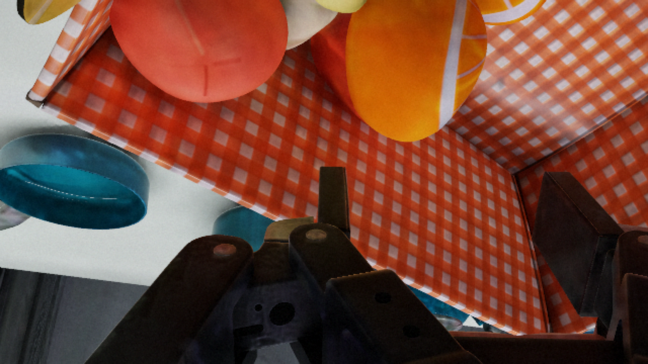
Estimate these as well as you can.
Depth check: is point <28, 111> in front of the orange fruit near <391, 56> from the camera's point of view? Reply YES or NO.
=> NO
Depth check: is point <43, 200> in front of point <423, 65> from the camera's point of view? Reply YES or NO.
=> NO
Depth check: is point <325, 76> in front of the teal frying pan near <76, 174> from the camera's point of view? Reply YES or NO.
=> YES
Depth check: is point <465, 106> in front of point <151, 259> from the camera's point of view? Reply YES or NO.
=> YES
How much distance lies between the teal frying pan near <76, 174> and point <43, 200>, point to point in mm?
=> 45
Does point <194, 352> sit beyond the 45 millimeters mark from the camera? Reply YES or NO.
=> YES
